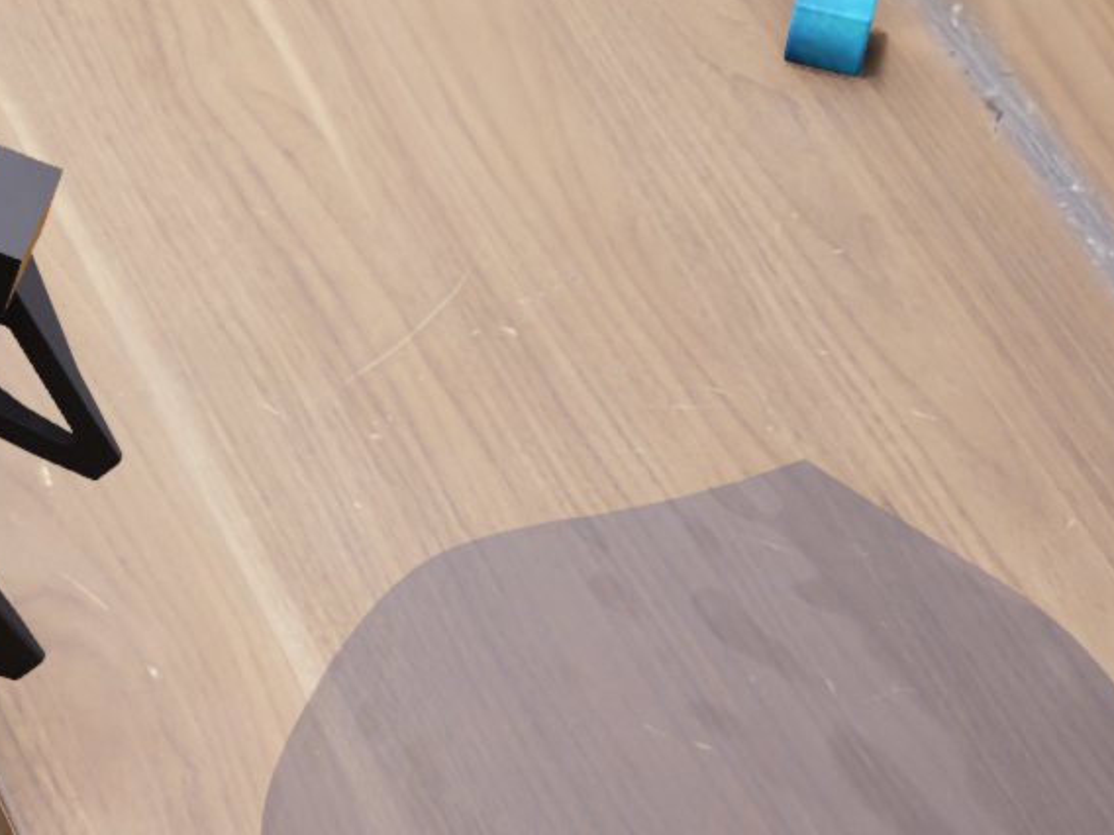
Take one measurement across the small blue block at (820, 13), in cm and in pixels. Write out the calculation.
True size ≈ 2.8 cm
Edge pixels: (794, 8), (870, 25)
Size in pixels = √((870 - 794)² + (25 - 8)²) = 78 px
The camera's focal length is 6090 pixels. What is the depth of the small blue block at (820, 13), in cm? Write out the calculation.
Depth = focal length × true size / size in pixels = 6090 × 2.8 / 78 = 218.6 cm
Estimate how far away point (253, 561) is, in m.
2.00
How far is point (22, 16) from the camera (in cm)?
219.3
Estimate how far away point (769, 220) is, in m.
2.16
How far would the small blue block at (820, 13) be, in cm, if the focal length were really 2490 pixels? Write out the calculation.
Depth = focal length × true size / size in pixels = 2490 × 2.8 / 78 = 89.4 cm
